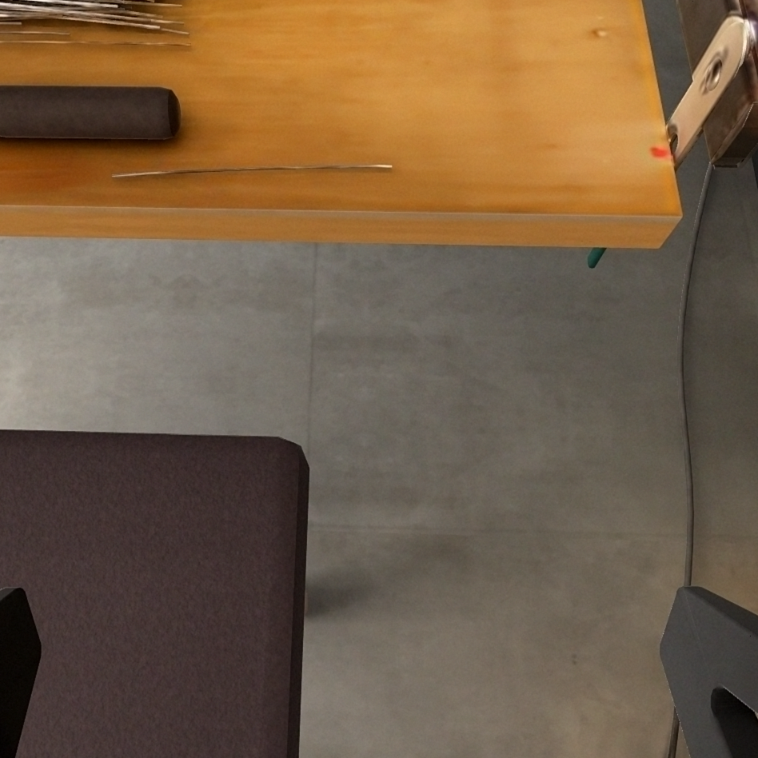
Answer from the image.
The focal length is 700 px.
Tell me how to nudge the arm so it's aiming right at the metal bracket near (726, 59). 9.5 cm to the right / 7.3 cm up.
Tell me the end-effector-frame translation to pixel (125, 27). 6.8 cm to the left / 8.0 cm up / 17.8 cm forward.
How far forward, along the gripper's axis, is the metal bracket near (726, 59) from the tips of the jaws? 12.3 cm.
